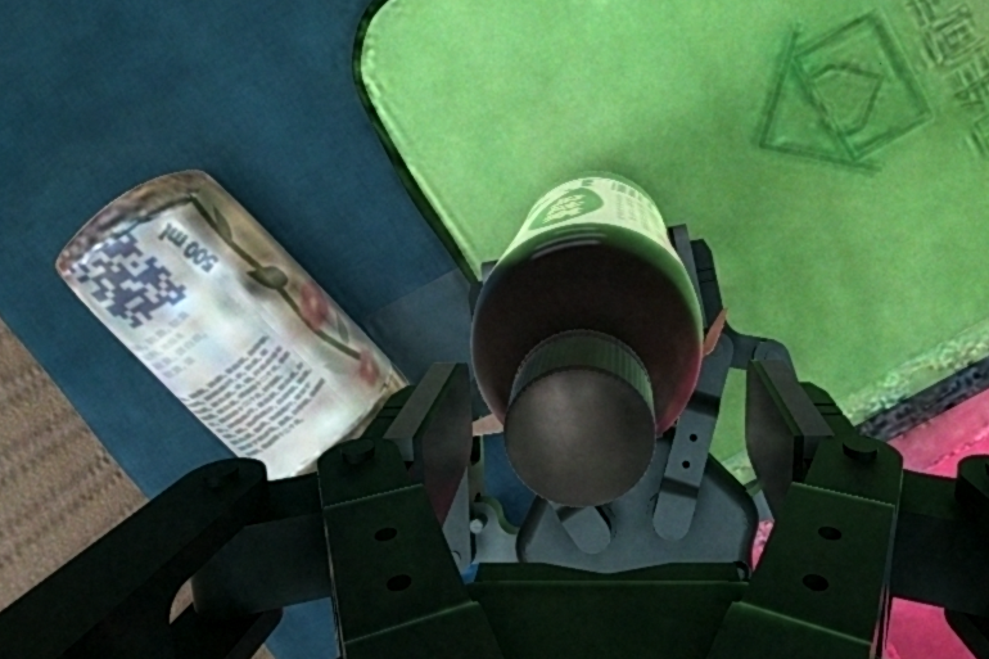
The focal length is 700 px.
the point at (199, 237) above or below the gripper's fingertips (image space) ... above
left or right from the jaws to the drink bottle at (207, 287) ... left
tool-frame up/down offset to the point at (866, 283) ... 2.2 cm down
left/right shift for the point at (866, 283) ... 12.3 cm to the right
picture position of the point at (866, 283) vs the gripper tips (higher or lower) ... higher
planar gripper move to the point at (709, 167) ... 4.7 cm to the right / 3.3 cm up
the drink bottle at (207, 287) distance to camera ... 27.7 cm
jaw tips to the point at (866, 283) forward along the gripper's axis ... 18.4 cm
